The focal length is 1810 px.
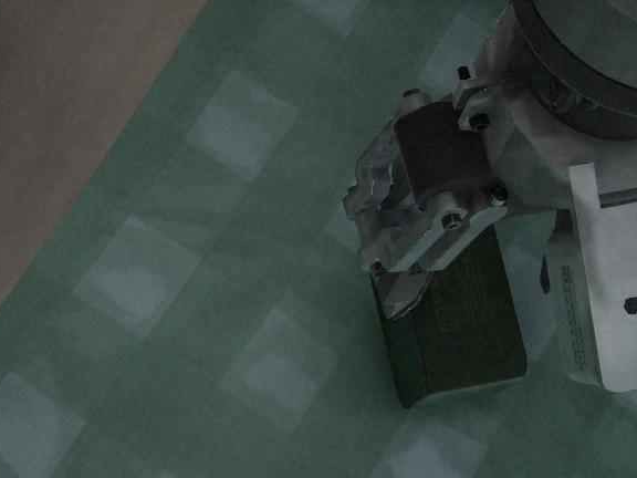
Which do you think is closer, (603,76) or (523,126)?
(603,76)

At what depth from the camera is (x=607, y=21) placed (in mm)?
406

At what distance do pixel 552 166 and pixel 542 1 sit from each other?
5.3 centimetres

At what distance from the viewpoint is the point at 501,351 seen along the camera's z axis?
0.615 meters

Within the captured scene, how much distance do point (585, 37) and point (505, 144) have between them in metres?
0.061

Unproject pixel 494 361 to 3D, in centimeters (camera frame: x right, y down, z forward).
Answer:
(6.0, 4.1, 61.4)

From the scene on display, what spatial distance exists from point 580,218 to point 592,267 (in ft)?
0.042

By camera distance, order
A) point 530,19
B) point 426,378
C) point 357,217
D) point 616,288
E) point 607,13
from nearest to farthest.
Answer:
point 607,13 < point 530,19 < point 616,288 < point 357,217 < point 426,378

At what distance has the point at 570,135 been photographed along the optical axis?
46.3 cm

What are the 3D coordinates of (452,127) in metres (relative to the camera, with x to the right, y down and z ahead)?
(0.037, -0.030, 0.495)

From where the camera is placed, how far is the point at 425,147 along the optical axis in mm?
498

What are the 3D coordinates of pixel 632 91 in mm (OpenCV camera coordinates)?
(73, -34, 424)

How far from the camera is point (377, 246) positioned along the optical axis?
53.1cm

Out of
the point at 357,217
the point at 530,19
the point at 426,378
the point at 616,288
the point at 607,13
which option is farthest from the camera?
the point at 426,378

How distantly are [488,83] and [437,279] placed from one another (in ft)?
0.498

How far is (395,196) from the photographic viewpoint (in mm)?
546

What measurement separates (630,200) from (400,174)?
0.070m

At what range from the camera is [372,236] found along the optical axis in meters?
0.537

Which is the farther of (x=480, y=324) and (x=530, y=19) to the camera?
(x=480, y=324)

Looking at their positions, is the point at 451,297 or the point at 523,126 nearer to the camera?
the point at 523,126

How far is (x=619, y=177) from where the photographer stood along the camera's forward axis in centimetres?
46.1

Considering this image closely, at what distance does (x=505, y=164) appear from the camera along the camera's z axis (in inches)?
18.76
